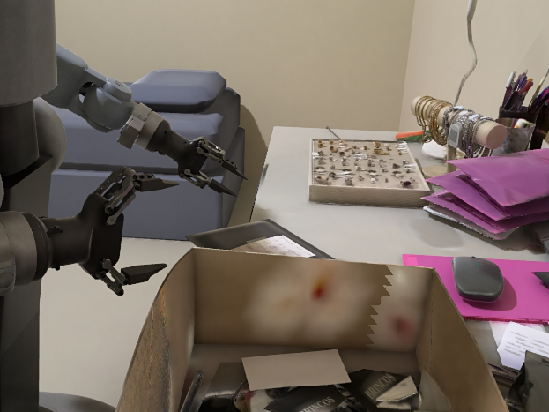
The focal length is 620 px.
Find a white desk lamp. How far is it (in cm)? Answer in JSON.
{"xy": [470, 12], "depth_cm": 116.1}
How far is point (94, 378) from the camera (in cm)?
178.1
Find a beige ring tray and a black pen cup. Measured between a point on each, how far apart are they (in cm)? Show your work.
Beige ring tray: pixel (380, 188), depth: about 99.1 cm
Black pen cup: pixel (512, 108), depth: about 126.3 cm
Offset in the image plane: about 37.4 cm
Depth offset = 126.3 - 99.1 = 27.2 cm
Total distance = sqrt(offset in the image plane^2 + depth offset^2) = sqrt(37.4^2 + 27.2^2) = 46.2 cm
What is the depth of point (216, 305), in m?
0.602
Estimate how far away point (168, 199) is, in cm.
258.0
